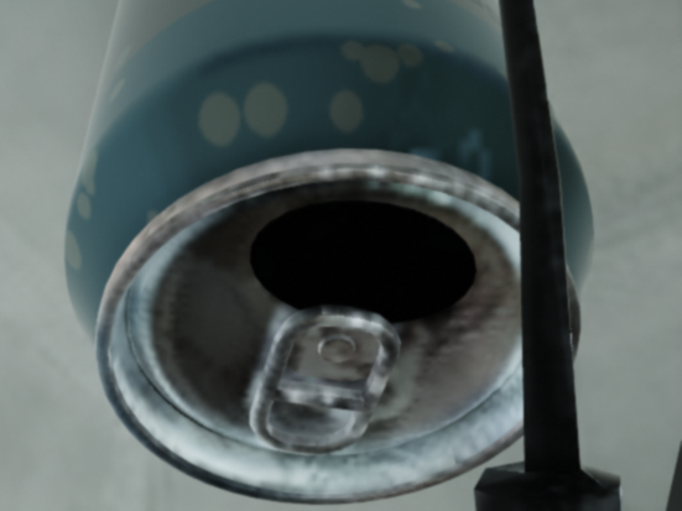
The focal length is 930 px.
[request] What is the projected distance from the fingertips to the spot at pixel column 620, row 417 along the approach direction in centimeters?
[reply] 8.7
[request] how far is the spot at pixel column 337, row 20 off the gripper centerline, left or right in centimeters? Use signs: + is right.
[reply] +0.8
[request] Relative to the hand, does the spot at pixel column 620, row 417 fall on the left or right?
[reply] right
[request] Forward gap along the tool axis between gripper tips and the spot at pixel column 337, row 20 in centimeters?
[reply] 1.1
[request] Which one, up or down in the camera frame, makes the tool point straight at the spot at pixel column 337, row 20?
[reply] up
